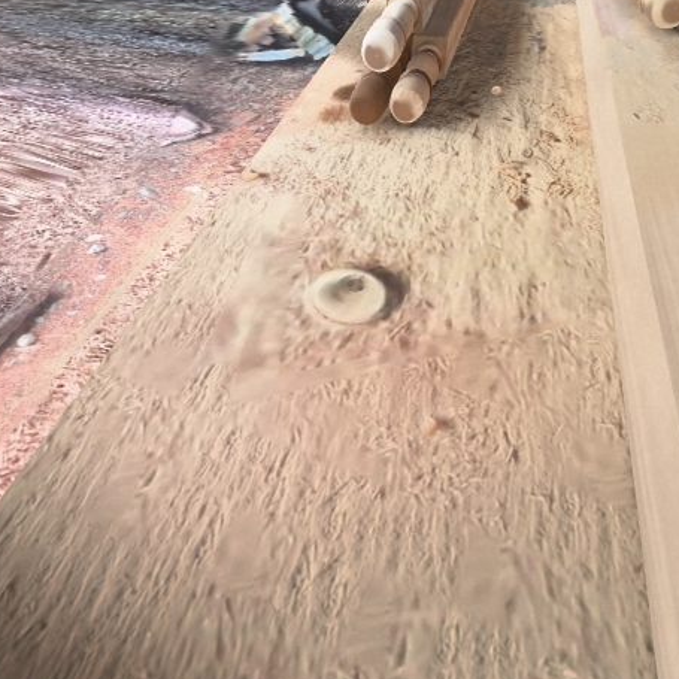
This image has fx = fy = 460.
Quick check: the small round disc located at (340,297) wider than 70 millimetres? Yes
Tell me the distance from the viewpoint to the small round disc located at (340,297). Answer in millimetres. 523 millimetres
